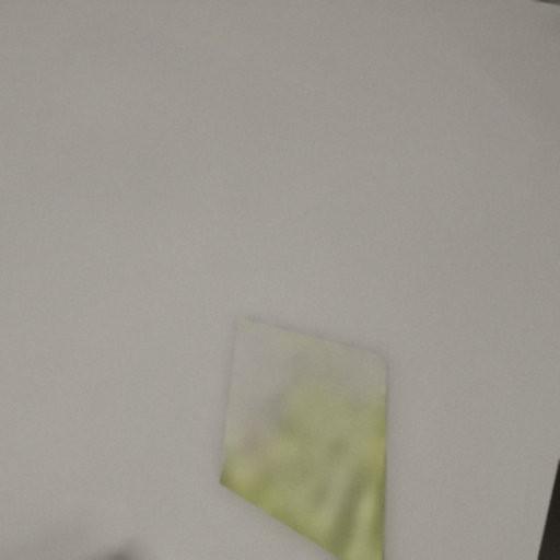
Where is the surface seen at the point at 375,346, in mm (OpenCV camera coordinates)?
(47, 32, 217)

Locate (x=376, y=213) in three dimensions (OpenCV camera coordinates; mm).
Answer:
(58, -40, 266)

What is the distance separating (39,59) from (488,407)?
443 millimetres

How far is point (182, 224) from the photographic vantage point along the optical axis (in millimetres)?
271

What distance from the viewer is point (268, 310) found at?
23.2cm

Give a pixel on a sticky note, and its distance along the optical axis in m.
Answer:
[310, 485], 0.181 m

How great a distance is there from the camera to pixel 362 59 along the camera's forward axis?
1.186ft

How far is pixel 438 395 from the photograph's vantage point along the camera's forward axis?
20.1 centimetres

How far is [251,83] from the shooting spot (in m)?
0.352

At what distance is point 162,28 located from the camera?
41.2 centimetres

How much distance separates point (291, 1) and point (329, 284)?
12.96 inches

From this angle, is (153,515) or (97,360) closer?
(153,515)

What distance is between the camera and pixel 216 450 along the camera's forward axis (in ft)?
0.635

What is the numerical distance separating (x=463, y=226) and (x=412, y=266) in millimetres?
42

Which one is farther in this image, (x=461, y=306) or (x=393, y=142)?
(x=393, y=142)

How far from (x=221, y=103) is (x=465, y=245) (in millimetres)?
209

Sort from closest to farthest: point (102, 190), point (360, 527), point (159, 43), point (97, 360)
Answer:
point (360, 527)
point (97, 360)
point (102, 190)
point (159, 43)

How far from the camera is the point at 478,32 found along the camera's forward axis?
1.227ft
